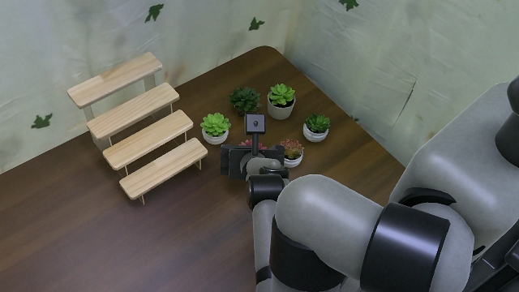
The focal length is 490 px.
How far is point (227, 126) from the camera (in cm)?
115.0
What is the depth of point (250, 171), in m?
0.951
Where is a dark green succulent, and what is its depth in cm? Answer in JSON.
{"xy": [239, 96], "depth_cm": 119.9}
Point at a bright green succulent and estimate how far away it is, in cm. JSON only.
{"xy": [283, 109], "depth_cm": 119.8}
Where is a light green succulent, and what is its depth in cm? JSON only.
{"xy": [217, 132], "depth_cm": 113.7}
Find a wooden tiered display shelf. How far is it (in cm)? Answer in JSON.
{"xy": [95, 87], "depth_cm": 100.0}
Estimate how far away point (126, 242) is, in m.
1.009
